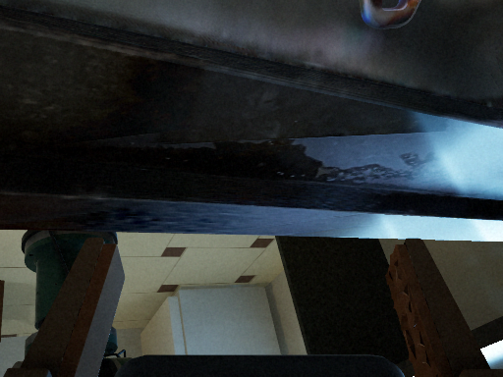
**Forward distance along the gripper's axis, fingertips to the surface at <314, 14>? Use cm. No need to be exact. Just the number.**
22

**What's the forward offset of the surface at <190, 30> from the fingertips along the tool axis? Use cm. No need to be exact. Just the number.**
15

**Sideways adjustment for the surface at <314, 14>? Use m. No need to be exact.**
right: 0.04

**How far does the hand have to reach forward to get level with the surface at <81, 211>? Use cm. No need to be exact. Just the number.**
12

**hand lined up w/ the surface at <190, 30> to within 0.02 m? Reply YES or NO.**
NO

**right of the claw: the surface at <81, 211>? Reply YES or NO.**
NO

